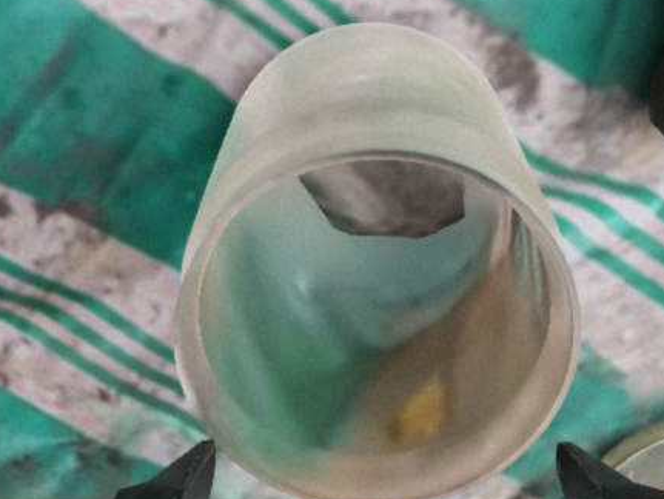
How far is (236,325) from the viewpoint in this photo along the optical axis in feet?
1.01

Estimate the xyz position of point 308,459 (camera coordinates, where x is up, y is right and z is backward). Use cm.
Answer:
(-6.3, -0.7, -27.2)

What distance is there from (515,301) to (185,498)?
16.4 centimetres

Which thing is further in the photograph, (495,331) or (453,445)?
(495,331)

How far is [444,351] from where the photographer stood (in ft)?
1.06

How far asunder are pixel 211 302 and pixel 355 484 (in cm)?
7.4

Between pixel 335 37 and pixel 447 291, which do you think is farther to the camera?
pixel 447 291

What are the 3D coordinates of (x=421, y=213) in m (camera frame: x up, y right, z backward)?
(0.014, 0.034, -0.344)

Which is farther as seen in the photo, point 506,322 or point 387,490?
point 506,322

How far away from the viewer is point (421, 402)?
305mm

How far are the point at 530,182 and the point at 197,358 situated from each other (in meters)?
0.10

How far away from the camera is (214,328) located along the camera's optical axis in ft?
0.95

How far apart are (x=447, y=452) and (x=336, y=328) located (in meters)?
0.09

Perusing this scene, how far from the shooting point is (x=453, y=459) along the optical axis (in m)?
0.27

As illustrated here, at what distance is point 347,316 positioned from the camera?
361 millimetres

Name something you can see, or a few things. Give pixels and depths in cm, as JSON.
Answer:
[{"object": "plastic jar", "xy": [264, 358], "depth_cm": 31.1}]

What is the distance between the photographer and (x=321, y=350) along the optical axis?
0.34m

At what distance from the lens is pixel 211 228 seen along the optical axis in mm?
223
